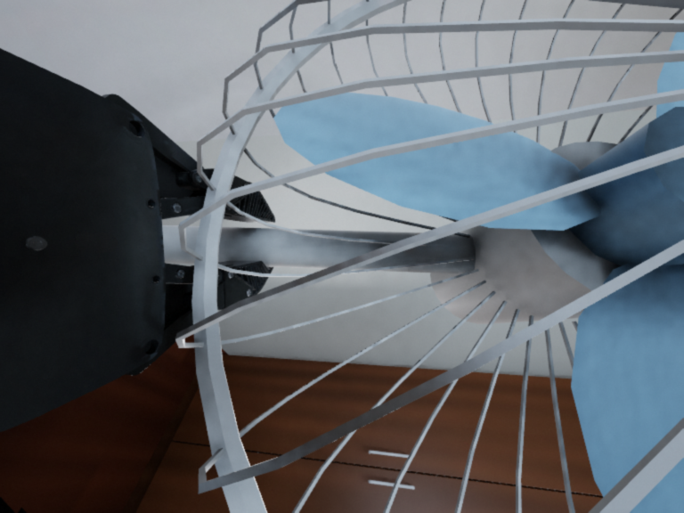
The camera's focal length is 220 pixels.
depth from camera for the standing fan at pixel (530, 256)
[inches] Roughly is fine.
It's roughly 5 inches from the lens.
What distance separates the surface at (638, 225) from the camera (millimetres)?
Maybe 87 millimetres.
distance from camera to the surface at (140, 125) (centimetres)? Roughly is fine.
Around 7 centimetres.
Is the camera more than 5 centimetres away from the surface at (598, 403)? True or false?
True.
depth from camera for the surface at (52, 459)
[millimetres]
Maybe 669 millimetres.
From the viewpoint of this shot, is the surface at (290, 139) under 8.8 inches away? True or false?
True.
